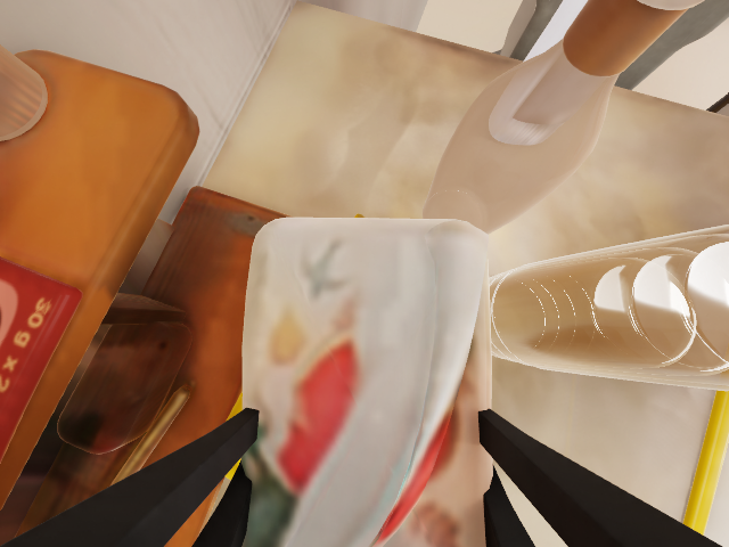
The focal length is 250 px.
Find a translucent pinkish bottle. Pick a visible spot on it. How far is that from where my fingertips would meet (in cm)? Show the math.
Where the fingertips would meet: pixel (366, 402), depth ≈ 10.4 cm
Translucent pinkish bottle: pixel (549, 119), depth ≈ 11.1 cm
Ahead = object depth - fingertip depth = 11.1 - 10.4 = 0.7 cm
Right of the fingertips ≈ 8.2 cm
Down from the fingertips ≈ -12.3 cm
Total distance = sqrt(ahead^2 + right^2 + down^2) = sqrt(0.7^2 + 8.2^2 + (-12.3)^2) = 14.8 cm
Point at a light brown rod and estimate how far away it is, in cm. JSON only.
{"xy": [154, 434], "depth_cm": 19.6}
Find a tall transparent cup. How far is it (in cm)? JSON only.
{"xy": [573, 326], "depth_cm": 12.2}
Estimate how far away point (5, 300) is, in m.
0.091
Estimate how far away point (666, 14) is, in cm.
7.7
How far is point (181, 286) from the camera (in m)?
0.230
